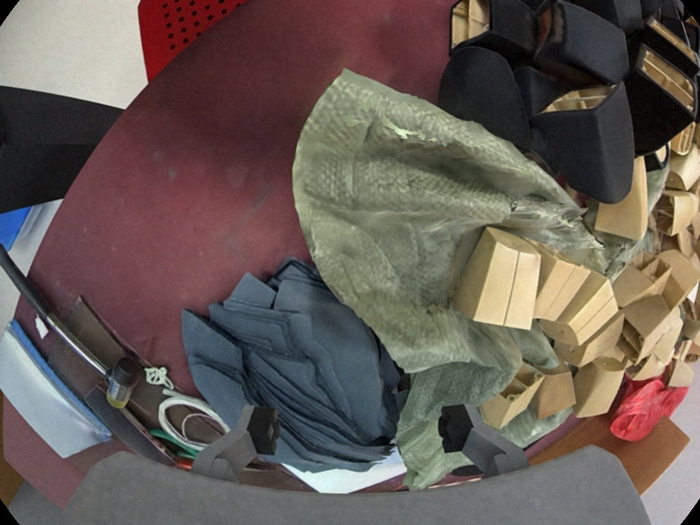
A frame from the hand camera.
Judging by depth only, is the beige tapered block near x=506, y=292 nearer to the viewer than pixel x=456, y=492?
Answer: no
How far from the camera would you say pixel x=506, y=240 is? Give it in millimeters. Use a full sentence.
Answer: The range from the camera to pixel x=506, y=240 is 211 mm.
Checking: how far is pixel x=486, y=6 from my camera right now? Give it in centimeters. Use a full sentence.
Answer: The distance between the lens and pixel x=486, y=6 is 15.0 cm.
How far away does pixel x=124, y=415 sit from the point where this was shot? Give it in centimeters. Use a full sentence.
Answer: Pixel x=124, y=415 sits 24.4 cm from the camera.
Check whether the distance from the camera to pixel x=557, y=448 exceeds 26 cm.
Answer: yes
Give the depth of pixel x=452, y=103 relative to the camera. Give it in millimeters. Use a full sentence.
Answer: In this image, the depth of pixel x=452, y=103 is roughly 171 mm.
